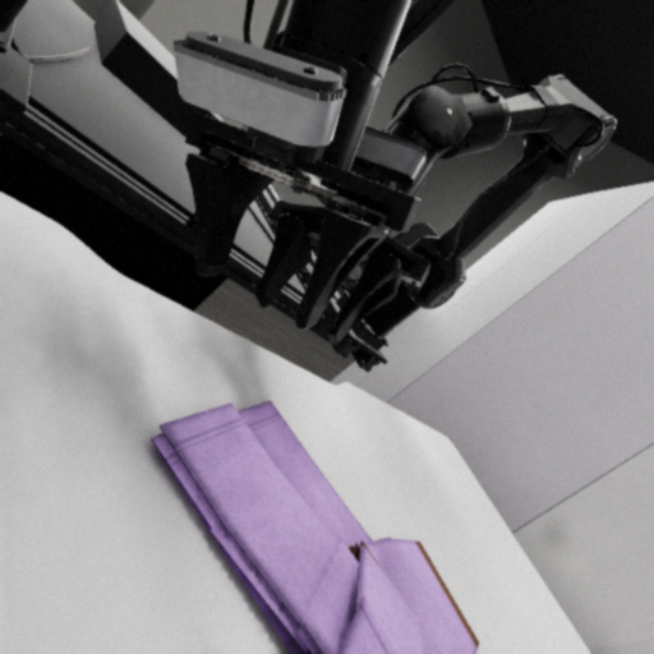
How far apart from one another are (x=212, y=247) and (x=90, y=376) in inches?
4.09

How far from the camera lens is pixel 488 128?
1.474ft

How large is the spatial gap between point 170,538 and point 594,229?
45.86 inches

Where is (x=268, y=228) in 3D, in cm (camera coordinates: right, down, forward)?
(-11.9, -20.2, 93.4)

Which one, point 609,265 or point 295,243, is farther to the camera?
point 609,265

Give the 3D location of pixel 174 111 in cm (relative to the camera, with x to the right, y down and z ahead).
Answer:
(-28.3, -39.9, 85.0)

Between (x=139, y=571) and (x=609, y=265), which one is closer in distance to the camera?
(x=139, y=571)

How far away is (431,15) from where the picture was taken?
49.4 centimetres

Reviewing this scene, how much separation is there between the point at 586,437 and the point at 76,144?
91.5 cm

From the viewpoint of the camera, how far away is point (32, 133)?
0.453 meters

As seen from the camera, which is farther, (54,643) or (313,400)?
(313,400)

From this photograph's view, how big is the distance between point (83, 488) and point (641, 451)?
87.4 centimetres

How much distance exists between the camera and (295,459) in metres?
0.372

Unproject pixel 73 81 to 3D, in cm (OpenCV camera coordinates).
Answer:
(-32.7, -31.7, 59.1)

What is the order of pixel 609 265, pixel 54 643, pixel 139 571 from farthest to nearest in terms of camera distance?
pixel 609 265
pixel 139 571
pixel 54 643

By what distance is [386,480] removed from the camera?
1.670 ft

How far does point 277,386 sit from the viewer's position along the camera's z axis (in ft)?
1.484

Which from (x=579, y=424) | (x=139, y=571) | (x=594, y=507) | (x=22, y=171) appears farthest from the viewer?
(x=579, y=424)

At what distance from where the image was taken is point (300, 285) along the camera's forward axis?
32.11 inches

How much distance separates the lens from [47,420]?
0.220m

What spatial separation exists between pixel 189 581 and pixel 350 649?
9.1 centimetres

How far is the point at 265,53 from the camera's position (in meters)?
0.182

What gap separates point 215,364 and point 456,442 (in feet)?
2.451
